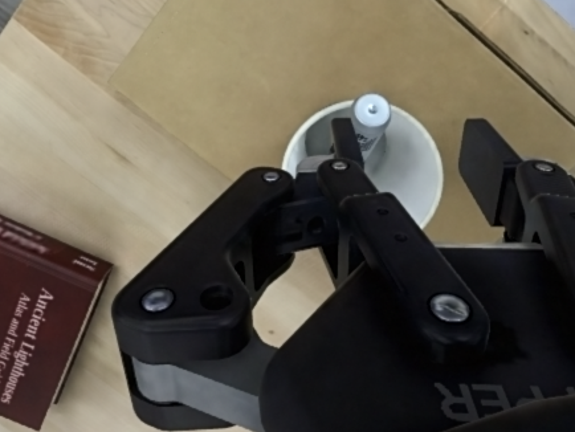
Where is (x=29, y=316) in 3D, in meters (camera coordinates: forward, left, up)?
(0.484, 0.259, -0.090)

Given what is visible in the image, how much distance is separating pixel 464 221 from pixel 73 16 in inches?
15.54

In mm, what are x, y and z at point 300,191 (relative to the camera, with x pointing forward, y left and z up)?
(124, -3, 9)

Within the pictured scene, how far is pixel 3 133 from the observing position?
45.1 centimetres

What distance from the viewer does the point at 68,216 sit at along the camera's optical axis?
0.48 m

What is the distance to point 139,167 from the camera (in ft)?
1.51

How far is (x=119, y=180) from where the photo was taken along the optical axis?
465 millimetres

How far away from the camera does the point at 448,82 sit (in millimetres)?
335

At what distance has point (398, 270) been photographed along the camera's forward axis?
82 mm

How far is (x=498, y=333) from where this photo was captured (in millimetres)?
79

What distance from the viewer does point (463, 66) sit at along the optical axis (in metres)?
0.33

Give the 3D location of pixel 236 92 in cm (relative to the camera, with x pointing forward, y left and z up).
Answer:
(34.4, 4.0, 10.1)

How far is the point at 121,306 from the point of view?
82 mm
